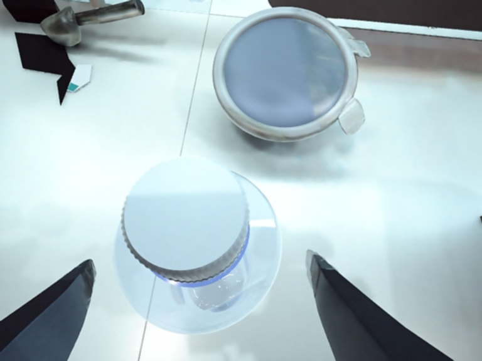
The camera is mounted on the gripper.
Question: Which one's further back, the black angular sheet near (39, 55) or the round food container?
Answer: The black angular sheet

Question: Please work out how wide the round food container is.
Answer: Approx. 16.1 centimetres

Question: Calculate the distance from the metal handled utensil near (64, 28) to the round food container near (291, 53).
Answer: Approx. 33.6 centimetres

